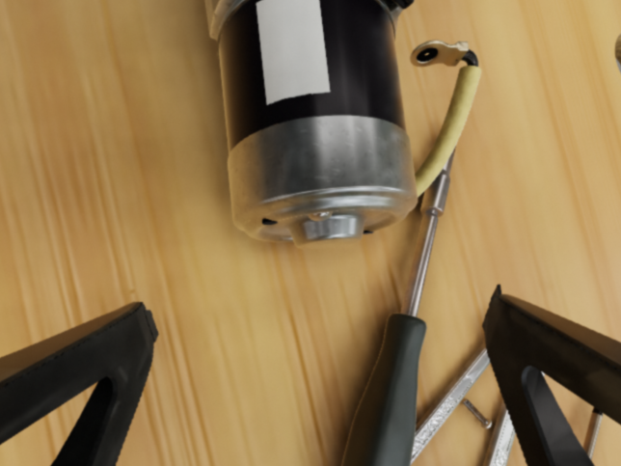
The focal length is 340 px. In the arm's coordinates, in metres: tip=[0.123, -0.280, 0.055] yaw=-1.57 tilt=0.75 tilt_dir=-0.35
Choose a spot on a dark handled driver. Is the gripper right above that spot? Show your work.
Dark handled driver: pixel (377, 424)
Spot straight below the gripper: (276, 312)
Gap right in the picture ≈ 0.038 m
Gap up in the picture ≈ -0.045 m
Picture right, in the arm's axes = (cos(yaw), sin(yaw)) = (cos(-1.57), sin(-1.57)) = (0.001, -1.000)
Picture up, in the arm's axes = (-sin(yaw), cos(yaw)) = (1.000, 0.001)
Move = gap right × picture right + gap up × picture up = 0.038 × (0.001, -1.000) + (-0.045) × (1.000, 0.001) = (-0.045, -0.038) m
Goal = tip + move = (0.123, -0.280) + (-0.045, -0.038) = (0.078, -0.318) m
Distance to move = √((-0.045)² + (-0.038)²) = 0.059 m
Lined up (within 0.02 m)? 0.059 ≥ 0.02, so no
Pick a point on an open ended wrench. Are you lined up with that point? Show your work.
Open ended wrench: pixel (497, 461)
Spot straight below the gripper: (276, 312)
Gap right in the picture ≈ 0.116 m
Gap up in the picture ≈ -0.078 m
Picture right, in the arm's axes = (cos(yaw), sin(yaw)) = (cos(-1.57), sin(-1.57)) = (0.001, -1.000)
Picture up, in the arm's axes = (-sin(yaw), cos(yaw)) = (1.000, 0.001)
Move = gap right × picture right + gap up × picture up = 0.116 × (0.001, -1.000) + (-0.078) × (1.000, 0.001) = (-0.078, -0.116) m
Goal = tip + move = (0.123, -0.280) + (-0.078, -0.116) = (0.045, -0.396) m
Distance to move = √((-0.078)² + (-0.116)²) = 0.140 m
Lined up (within 0.02 m)? 0.140 ≥ 0.02, so no
